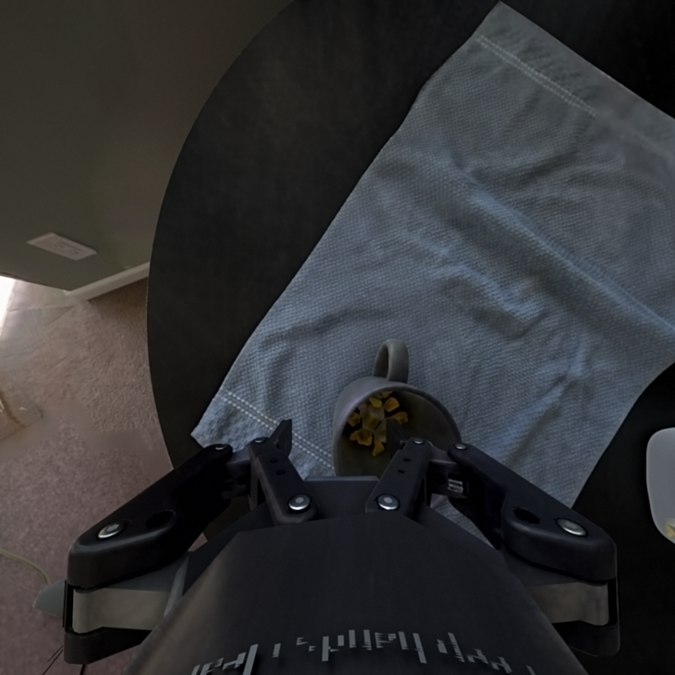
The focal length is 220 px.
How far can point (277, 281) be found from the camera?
26.0 centimetres

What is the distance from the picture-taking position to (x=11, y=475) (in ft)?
3.046

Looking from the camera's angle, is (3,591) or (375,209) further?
(3,591)

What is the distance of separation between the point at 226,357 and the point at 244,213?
17.3 centimetres

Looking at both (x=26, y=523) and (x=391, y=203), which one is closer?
(x=391, y=203)

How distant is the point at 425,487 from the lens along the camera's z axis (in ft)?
0.296

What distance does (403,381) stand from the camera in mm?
169

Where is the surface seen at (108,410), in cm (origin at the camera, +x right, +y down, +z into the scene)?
(-99.3, 31.5, 95.4)

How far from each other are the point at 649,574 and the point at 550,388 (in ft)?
0.792

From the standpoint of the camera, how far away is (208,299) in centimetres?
25.7

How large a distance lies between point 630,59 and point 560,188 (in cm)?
21.4

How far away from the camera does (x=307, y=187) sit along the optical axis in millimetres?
267

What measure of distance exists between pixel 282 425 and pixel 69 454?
1.438 meters

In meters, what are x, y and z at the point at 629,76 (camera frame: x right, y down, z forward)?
(0.384, -0.343, 0.289)

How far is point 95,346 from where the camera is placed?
37.96 inches

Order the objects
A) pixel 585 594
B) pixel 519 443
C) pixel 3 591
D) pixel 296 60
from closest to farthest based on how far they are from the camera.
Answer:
pixel 585 594, pixel 519 443, pixel 296 60, pixel 3 591

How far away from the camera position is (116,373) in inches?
37.87
